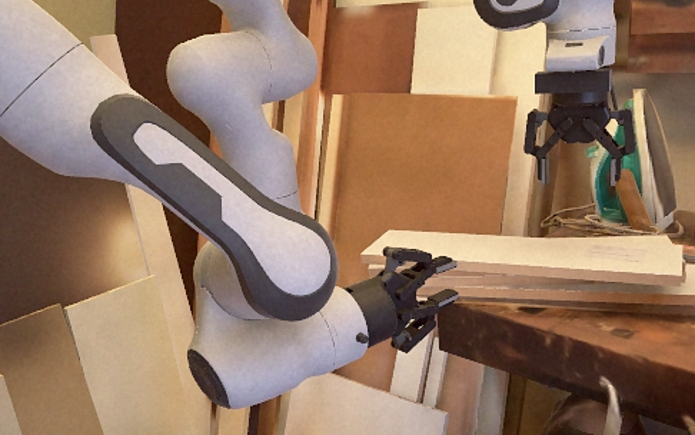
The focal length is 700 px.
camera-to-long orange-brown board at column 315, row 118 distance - 172 cm
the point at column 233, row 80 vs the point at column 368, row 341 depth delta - 23 cm
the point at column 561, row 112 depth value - 94 cm
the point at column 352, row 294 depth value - 77 cm
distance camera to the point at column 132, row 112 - 60 cm
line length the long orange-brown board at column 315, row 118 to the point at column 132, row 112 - 113 cm
